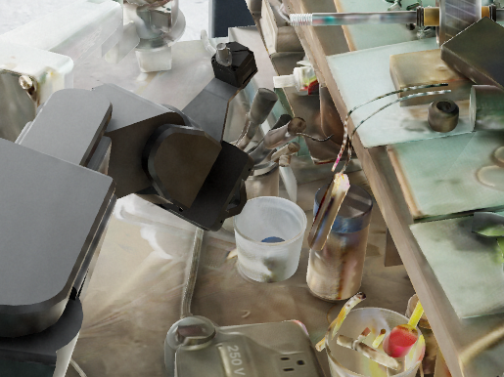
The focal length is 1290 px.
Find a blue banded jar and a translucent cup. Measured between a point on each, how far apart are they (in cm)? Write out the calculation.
Blue banded jar: pixel (335, 272), depth ~ 113.1 cm
Translucent cup: pixel (247, 228), depth ~ 118.9 cm
Difference in the image plane ~ 8.8 cm
Depth difference = 118.9 - 113.1 = 5.8 cm
Total distance = sqrt(difference in the image plane**2 + depth difference**2) = sqrt(8.8**2 + 5.8**2) = 10.5 cm
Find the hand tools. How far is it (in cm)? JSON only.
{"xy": [281, 134], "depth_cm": 112.5}
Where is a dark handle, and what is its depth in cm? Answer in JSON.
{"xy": [492, 223], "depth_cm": 67.7}
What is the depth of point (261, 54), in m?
1.40
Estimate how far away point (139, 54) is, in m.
1.42
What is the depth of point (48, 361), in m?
0.60
